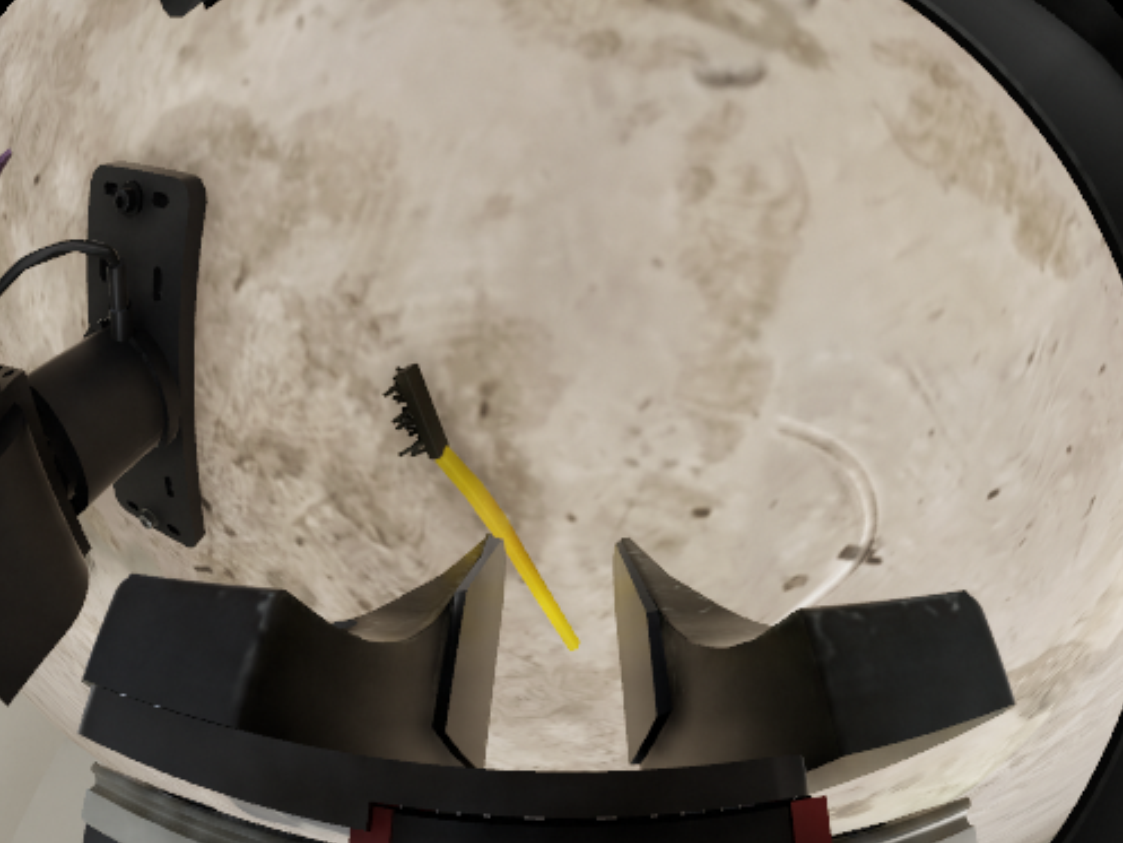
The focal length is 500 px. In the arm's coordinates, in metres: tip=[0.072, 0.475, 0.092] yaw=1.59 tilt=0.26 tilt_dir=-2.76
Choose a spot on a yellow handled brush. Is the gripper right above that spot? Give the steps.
Yellow handled brush: pixel (450, 464)
Where the gripper would land: (571, 444)
Error right in the image ≈ -0.044 m
Error up in the image ≈ -0.004 m
Image right, in the arm's axes = (cos(yaw), sin(yaw)) = (cos(1.59), sin(1.59)) = (-0.019, 1.000)
Image up, in the arm's axes = (-sin(yaw), cos(yaw)) = (-1.000, -0.019)
Move = error right × image right + error up × image up = -0.044 × (-0.019, 1.000) + (-0.004) × (-1.000, -0.019) = (0.005, -0.044) m
New position = tip + move = (0.072, 0.475) + (0.005, -0.044) = (0.077, 0.431) m
Distance to move = √(0.005² + (-0.044)²) = 0.044 m
Lined up (within 0.02 m)? 0.044 ≥ 0.02, so no
